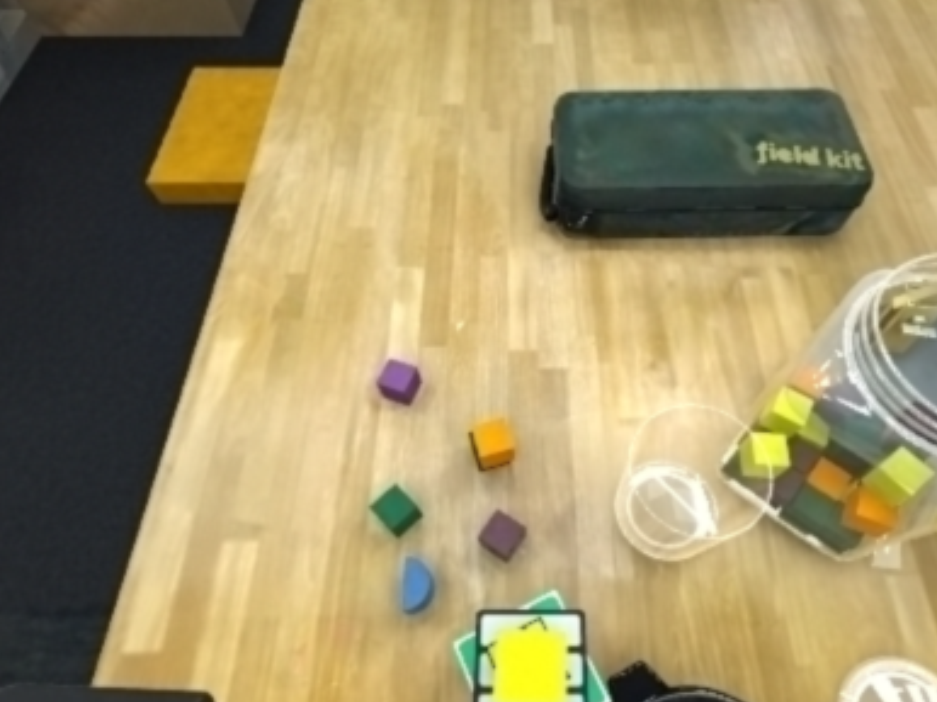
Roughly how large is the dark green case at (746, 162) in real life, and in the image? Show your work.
Real span ≈ 29.8 cm
Endpoints: (543, 165), (868, 161)
Span in pixels = √((868 - 543)² + (165 - 161)²) = 325 px
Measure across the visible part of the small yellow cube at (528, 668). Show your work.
Real span ≈ 2.5 cm
Endpoints: (495, 667), (565, 671)
Span in pixels = √((565 - 495)² + (671 - 667)²) = 70 px
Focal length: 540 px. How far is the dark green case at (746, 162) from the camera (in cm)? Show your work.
Distance from the camera = focal length × real span / span in pixels = 540 × 29.8 / 325 = 49.5 cm
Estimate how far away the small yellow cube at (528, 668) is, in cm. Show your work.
Distance from the camera = focal length × real span / span in pixels = 540 × 2.5 / 70 = 19.3 cm
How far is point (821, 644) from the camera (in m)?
0.382
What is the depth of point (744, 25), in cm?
70.7
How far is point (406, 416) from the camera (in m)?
0.459
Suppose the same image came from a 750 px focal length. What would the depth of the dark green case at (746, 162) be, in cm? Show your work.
Distance from the camera = focal length × real span / span in pixels = 750 × 29.8 / 325 = 68.8 cm
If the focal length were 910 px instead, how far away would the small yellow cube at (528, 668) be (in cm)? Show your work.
Distance from the camera = focal length × real span / span in pixels = 910 × 2.5 / 70 = 32.5 cm
